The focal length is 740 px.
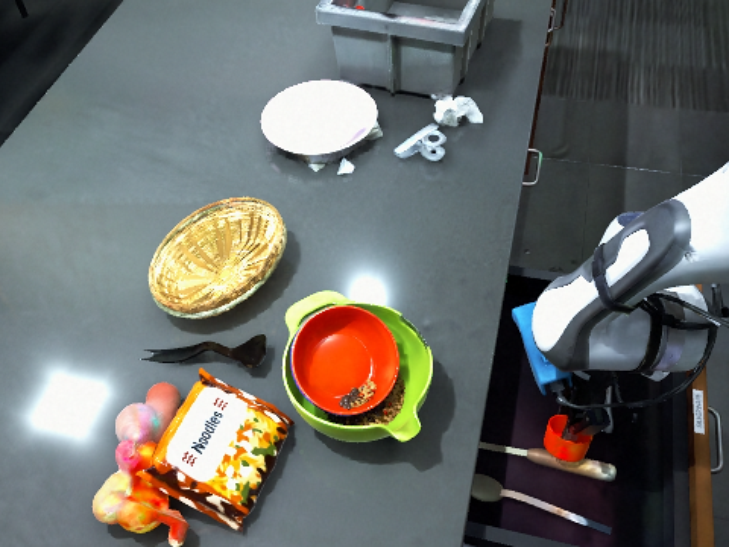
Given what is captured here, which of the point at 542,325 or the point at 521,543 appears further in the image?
the point at 521,543

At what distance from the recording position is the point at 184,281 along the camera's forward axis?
1.105 meters

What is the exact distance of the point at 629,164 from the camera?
101.79 inches

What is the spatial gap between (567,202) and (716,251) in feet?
6.343

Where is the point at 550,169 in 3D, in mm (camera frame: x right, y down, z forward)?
(644, -361, 2592)

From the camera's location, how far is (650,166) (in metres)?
2.575

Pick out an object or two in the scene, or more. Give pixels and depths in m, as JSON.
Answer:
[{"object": "red bowl", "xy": [369, 348], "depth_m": 0.990}, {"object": "wicker basket", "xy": [179, 295], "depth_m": 1.095}, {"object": "white plate", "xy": [345, 111], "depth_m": 1.377}]

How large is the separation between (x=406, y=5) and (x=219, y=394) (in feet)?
3.445

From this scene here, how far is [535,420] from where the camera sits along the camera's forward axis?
108.8 cm

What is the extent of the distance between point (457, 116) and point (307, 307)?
0.526 meters

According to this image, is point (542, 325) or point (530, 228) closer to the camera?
point (542, 325)

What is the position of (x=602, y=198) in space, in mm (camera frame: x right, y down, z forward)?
(788, -250, 2488)

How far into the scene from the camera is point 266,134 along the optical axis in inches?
51.19

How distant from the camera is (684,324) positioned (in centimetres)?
75.0

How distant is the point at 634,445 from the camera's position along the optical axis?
3.462 feet

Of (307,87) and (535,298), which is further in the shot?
(307,87)

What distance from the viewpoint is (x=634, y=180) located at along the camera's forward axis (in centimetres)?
253.6

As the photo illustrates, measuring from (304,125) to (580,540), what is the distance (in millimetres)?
830
